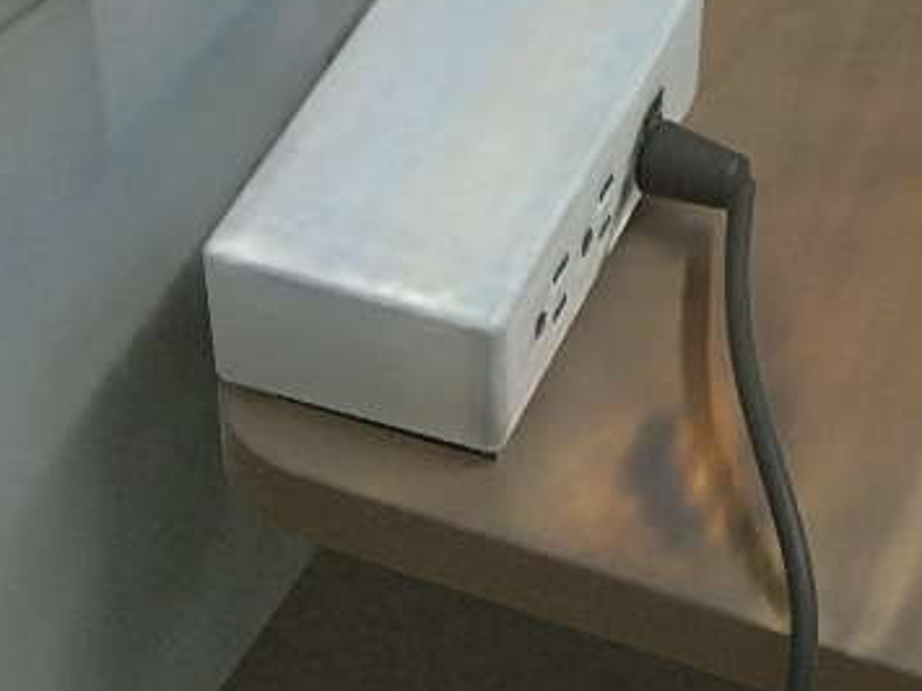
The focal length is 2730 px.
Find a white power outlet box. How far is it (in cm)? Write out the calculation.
Location: (354, 310)
Opposite edges: (312, 90), (609, 253)
Apparent size = sqrt((609 - 312)^2 + (253 - 90)^2) = 339 px
Real size ≈ 8.1 cm
Distance from the camera = focal length * real size / apparent size = 2730 * 8.1 / 339 = 65.2 cm
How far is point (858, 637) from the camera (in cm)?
61.4
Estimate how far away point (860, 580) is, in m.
0.625
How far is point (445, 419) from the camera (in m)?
0.625
